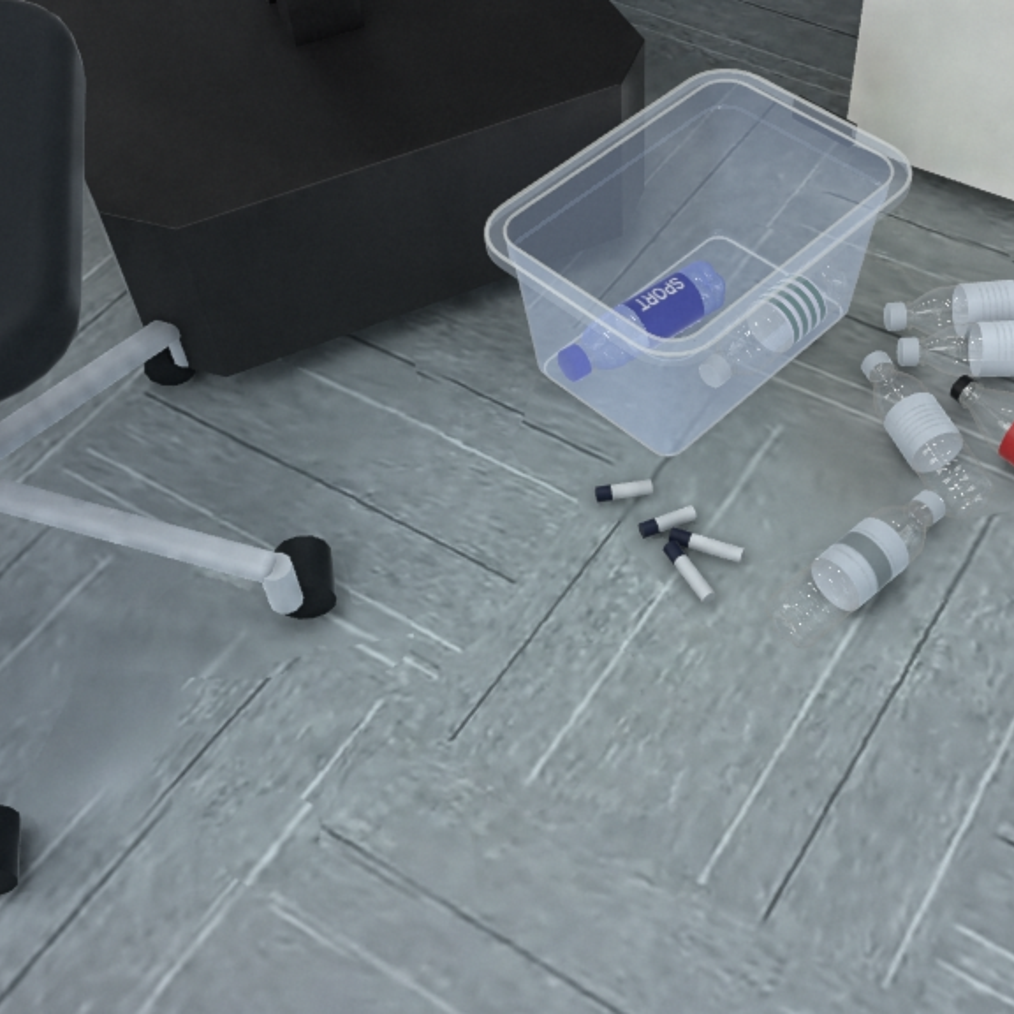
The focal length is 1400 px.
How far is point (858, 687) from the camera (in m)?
1.290
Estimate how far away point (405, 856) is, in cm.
120.3
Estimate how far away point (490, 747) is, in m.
1.265
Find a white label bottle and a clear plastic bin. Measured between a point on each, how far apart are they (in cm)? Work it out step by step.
White label bottle: at (942, 465), depth ~ 138.0 cm
Clear plastic bin: at (682, 194), depth ~ 159.0 cm
Gap across the image ~ 39.8 cm
Depth gap = 159.0 - 138.0 = 21.0 cm
Distance = sqrt(gap across the image**2 + depth gap**2) = sqrt(39.8**2 + 21.0**2) = 45.0 cm
